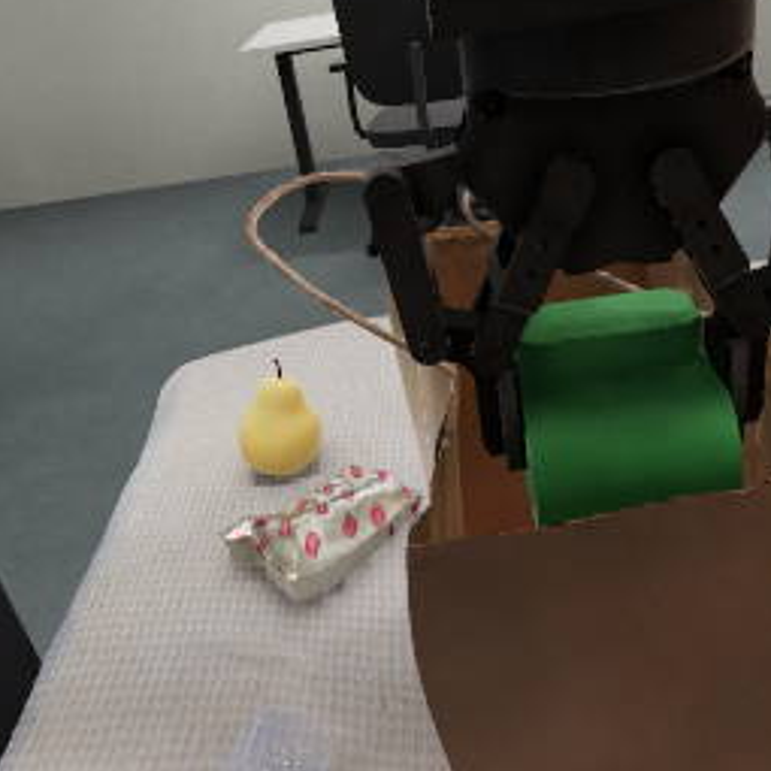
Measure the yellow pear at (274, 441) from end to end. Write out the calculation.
True size: about 7.9 cm
Edge pixels: (259, 471), (302, 392)
Size in pixels = sqrt((302 - 259)^2 + (471 - 392)^2) = 90 px
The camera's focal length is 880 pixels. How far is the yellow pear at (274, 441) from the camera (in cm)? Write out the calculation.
Depth = focal length * true size / size in pixels = 880 * 7.9 / 90 = 77.2 cm
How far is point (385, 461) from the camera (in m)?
0.79
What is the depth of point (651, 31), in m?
0.19
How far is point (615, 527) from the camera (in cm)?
24.6
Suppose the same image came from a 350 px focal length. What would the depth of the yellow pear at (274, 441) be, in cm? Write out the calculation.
Depth = focal length * true size / size in pixels = 350 * 7.9 / 90 = 30.7 cm
